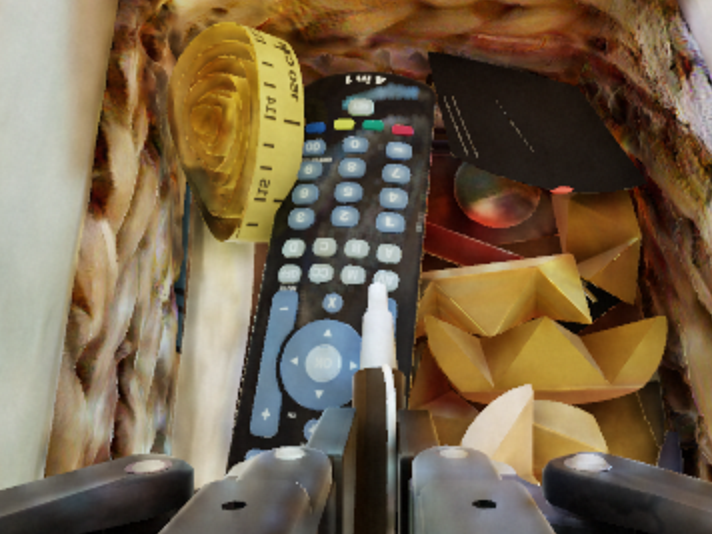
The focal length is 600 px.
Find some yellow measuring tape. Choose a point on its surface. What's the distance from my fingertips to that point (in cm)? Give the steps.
Where the fingertips would meet: pixel (378, 458), depth ≈ 13.1 cm
Yellow measuring tape: pixel (253, 81), depth ≈ 18.8 cm
Ahead = object depth − fingertip depth = 18.8 − 13.1 = 5.7 cm
Right of the fingertips ≈ -4.0 cm
Down from the fingertips ≈ -9.6 cm
Straight-line distance = √(ahead² + right² + down²) = √(5.7² + (-4.0)² + (-9.6)²) = 11.9 cm
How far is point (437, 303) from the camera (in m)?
0.195
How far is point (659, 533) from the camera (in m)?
0.070
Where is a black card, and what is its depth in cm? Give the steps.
Location: (483, 113)
Edge pixels: (438, 104), (627, 156)
Span in pixels = √((627 − 438)² + (156 − 104)²) = 196 px
Real span ≈ 7.0 cm
Distance from the camera = focal length × real span / span in pixels = 600 × 7.0 / 196 = 21.4 cm
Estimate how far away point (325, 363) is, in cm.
16.8
